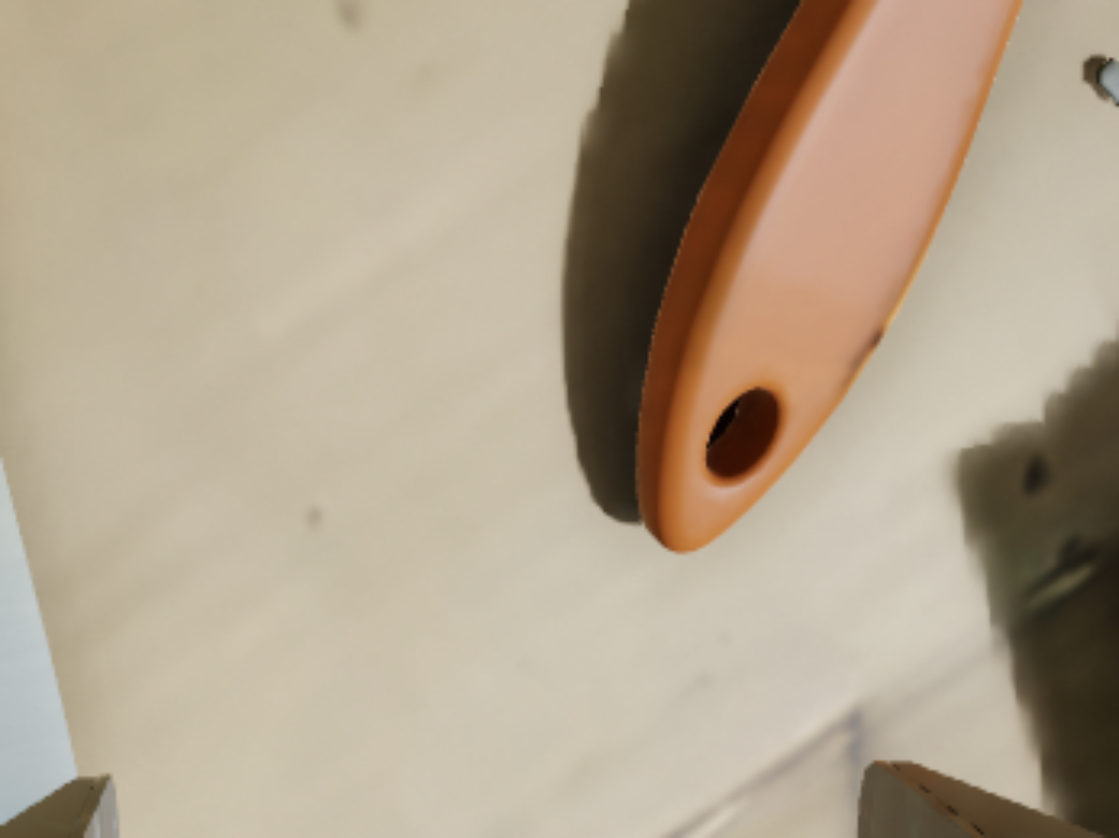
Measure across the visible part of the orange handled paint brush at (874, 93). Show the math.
Real size: about 2.2 cm
Opposite edges: (777, 45), (970, 141)
Apparent size = sqrt((970 - 777)^2 + (141 - 45)^2) = 216 px
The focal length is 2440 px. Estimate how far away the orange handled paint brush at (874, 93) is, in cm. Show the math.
Distance = focal length * real size / apparent size = 2440 * 2.2 / 216 = 24.9 cm
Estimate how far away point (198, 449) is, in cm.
25.3
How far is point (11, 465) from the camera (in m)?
0.249
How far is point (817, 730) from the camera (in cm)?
27.9
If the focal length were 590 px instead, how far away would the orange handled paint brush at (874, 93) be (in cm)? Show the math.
Distance = focal length * real size / apparent size = 590 * 2.2 / 216 = 6.0 cm
